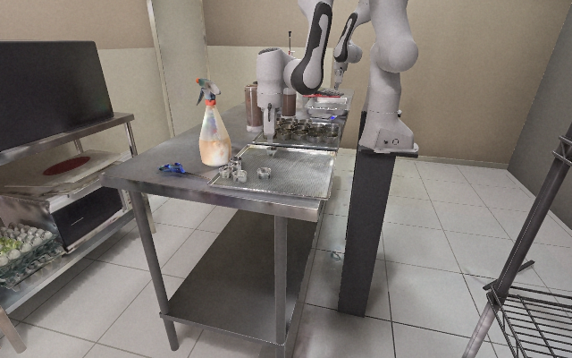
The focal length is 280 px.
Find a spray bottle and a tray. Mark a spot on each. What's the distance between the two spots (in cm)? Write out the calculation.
Spray bottle: at (218, 140), depth ≈ 90.7 cm
Tray: at (343, 106), depth ≈ 180.8 cm
Gap across the image ≈ 67.9 cm
Depth gap = 180.8 - 90.7 = 90.1 cm
Distance = sqrt(gap across the image^2 + depth gap^2) = sqrt(67.9^2 + 90.1^2) = 112.8 cm
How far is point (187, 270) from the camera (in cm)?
175.1
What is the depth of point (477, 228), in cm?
217.4
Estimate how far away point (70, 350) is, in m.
1.299
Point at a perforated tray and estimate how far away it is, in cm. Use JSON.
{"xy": [290, 170], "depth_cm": 91.4}
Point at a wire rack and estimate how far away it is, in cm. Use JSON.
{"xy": [498, 290], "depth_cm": 63.9}
